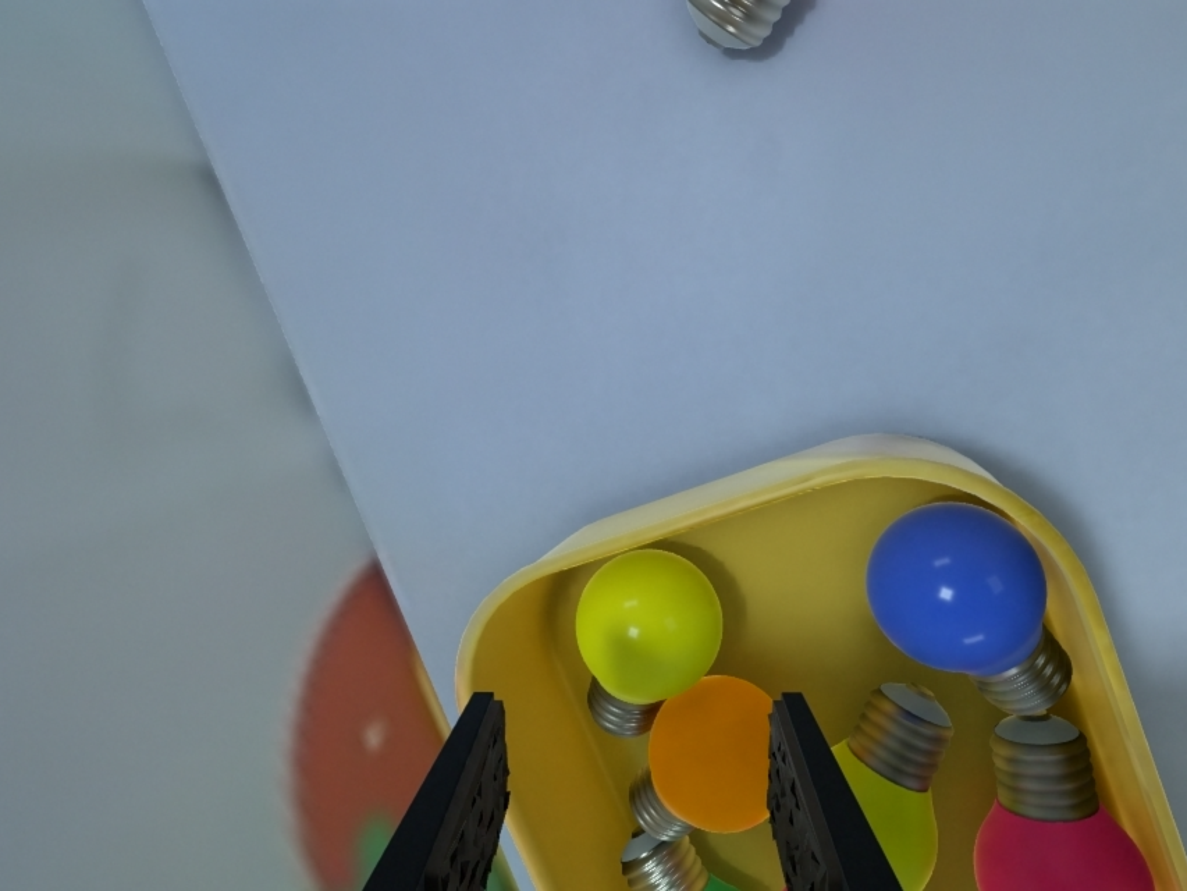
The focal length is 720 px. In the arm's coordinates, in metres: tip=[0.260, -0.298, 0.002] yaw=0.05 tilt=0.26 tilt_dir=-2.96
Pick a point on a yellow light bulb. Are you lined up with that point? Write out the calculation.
Yellow light bulb: at (629, 646)
Where the gripper would land: (691, 629)
Gap right in the picture ≈ -0.015 m
Gap up in the picture ≈ -0.003 m
Picture right, in the arm's axes = (cos(yaw), sin(yaw)) = (cos(0.05), sin(0.05)) = (0.999, 0.050)
Picture up, in the arm's axes = (-sin(yaw), cos(yaw)) = (-0.050, 0.999)
Move = gap right × picture right + gap up × picture up = -0.015 × (0.999, 0.050) + (-0.003) × (-0.050, 0.999) = (-0.015, -0.004) m
Goal = tip + move = (0.260, -0.298) + (-0.015, -0.004) = (0.245, -0.302) m
Distance to move = √((-0.015)² + (-0.004)²) = 0.016 m
Lined up (within 0.02 m)? 0.016 < 0.02, so yes
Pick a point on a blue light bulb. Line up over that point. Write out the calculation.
Blue light bulb: at (938, 606)
Where the gripper would land: (691, 629)
Gap right in the picture ≈ 0.060 m
Gap up in the picture ≈ 0.018 m
Picture right, in the arm's axes = (cos(yaw), sin(yaw)) = (cos(0.05), sin(0.05)) = (0.999, 0.050)
Picture up, in the arm's axes = (-sin(yaw), cos(yaw)) = (-0.050, 0.999)
Move = gap right × picture right + gap up × picture up = 0.060 × (0.999, 0.050) + 0.018 × (-0.050, 0.999) = (0.059, 0.021) m
Goal = tip + move = (0.260, -0.298) + (0.059, 0.021) = (0.319, -0.277) m
Distance to move = √(0.059² + 0.021²) = 0.063 m
Lined up before moving (within 0.02 m)? 0.063 ≥ 0.02, so no
